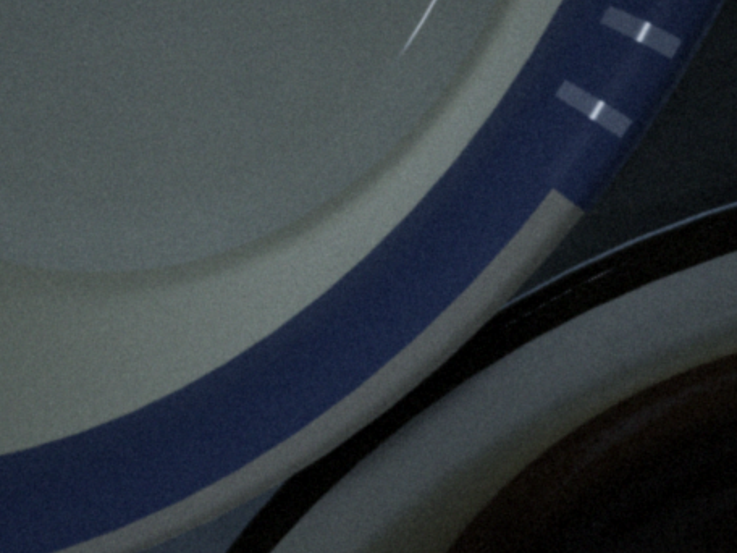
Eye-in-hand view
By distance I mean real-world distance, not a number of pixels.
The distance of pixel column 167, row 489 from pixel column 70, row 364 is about eight centimetres.
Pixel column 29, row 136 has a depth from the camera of thirty centimetres.
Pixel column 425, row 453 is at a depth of sixteen centimetres.
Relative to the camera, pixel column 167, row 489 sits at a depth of sixteen centimetres.
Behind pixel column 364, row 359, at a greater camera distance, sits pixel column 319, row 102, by thirteen centimetres.
